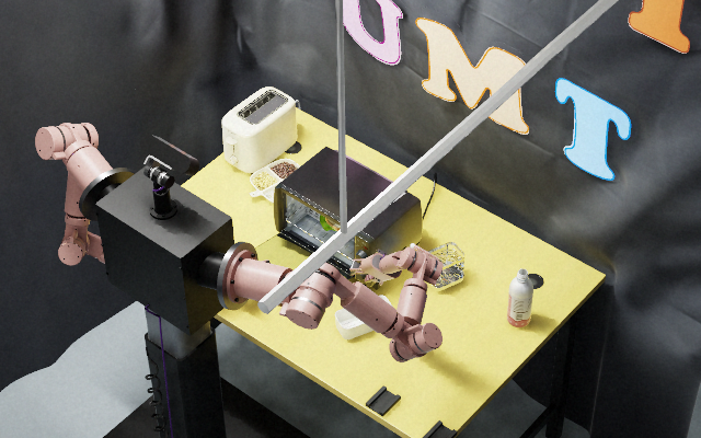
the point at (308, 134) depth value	16.5 feet.
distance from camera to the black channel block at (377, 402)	14.0 feet.
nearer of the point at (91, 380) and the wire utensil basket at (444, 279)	The wire utensil basket at (444, 279).
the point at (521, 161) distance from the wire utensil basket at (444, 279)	1.3 feet.
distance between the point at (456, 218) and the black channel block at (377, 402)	2.4 feet.
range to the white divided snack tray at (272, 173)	16.0 feet.
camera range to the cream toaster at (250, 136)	15.7 feet.
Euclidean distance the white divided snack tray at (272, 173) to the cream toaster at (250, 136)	0.5 feet.
